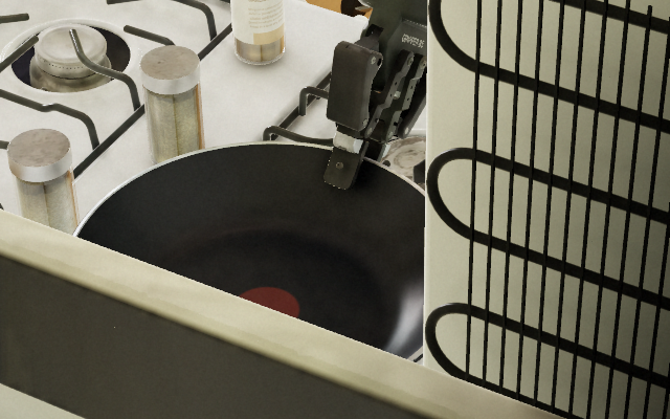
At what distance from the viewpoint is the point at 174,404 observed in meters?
0.907

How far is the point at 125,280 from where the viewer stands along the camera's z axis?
0.891 meters

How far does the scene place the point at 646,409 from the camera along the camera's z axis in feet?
2.721

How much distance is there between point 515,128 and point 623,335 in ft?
0.404

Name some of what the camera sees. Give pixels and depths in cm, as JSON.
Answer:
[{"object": "stove grate", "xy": [128, 124], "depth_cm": 145.3}, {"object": "spice jar", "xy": [255, 20], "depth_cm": 148.2}]

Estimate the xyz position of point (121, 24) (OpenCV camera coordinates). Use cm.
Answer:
(-18.7, -16.2, 160.6)

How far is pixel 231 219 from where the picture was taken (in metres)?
1.310

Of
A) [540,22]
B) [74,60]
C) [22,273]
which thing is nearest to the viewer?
[540,22]

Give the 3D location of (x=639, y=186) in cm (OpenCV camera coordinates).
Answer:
(12.9, -1.0, 77.6)

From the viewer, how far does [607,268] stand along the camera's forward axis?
32.00 inches

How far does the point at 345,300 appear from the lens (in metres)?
1.249

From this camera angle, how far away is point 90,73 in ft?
5.074

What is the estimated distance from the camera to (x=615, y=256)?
80.6cm

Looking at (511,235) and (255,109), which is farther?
(255,109)

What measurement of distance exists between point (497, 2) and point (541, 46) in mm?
34

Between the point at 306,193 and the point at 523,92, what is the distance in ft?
1.790

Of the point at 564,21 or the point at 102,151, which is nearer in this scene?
the point at 564,21

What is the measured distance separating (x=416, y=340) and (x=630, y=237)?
0.408 metres
